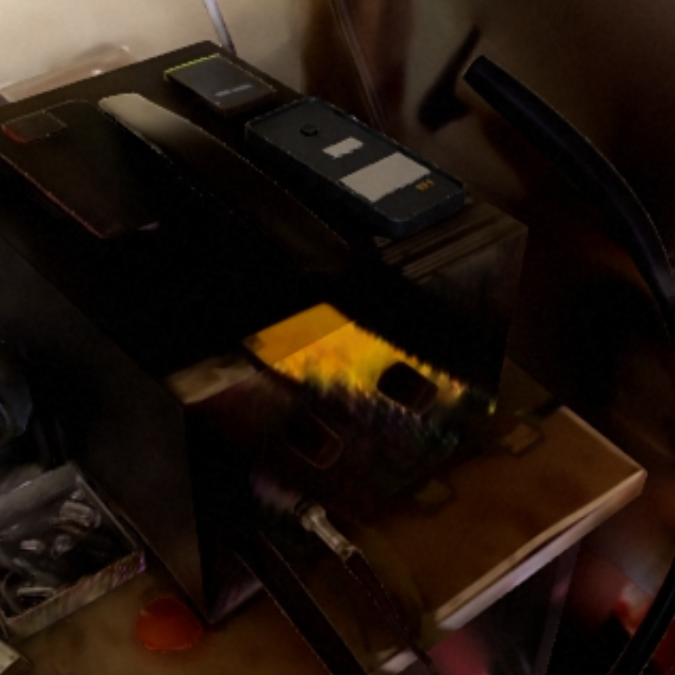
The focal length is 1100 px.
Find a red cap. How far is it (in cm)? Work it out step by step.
Position in the image: (169, 616)
Endpoints: (152, 649), (185, 605)
Span in the image = sqrt((185 - 152)^2 + (649 - 605)^2) = 55 px
True span: about 2.6 cm
Distance from the camera = focal length * true span / span in the image = 1100 * 2.6 / 55 = 52.0 cm
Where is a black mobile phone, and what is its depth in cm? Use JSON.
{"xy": [294, 139], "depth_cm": 55.5}
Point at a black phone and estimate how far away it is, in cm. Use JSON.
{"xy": [54, 152], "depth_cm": 53.5}
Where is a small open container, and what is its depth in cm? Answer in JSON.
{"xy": [3, 512], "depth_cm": 55.4}
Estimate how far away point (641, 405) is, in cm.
89.4
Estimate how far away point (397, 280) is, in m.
0.49
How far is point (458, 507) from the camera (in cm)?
57.1
